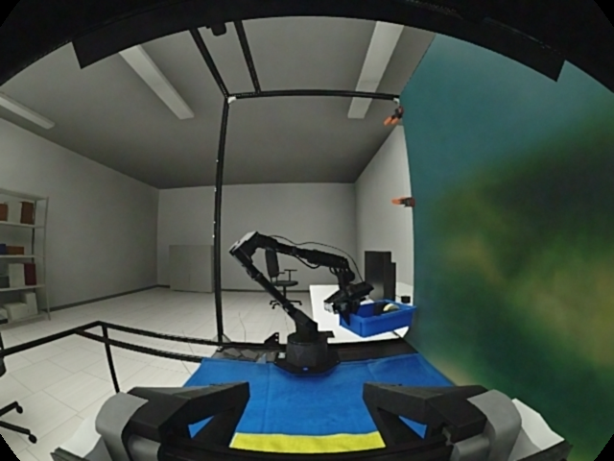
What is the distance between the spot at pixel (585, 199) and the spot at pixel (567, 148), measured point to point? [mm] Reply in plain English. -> Roughly 85 millimeters in a straight line.
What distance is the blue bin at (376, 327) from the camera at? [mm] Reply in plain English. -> It's about 756 millimeters away.
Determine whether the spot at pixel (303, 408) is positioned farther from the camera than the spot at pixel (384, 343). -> no
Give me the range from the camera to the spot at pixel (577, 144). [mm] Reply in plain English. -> Depth: 206 millimeters.
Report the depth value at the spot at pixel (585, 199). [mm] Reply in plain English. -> That's 203 millimeters.
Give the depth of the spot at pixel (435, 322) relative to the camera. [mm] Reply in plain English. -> 687 millimeters.
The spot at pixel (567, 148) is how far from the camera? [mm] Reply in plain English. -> Roughly 227 millimeters from the viewpoint.
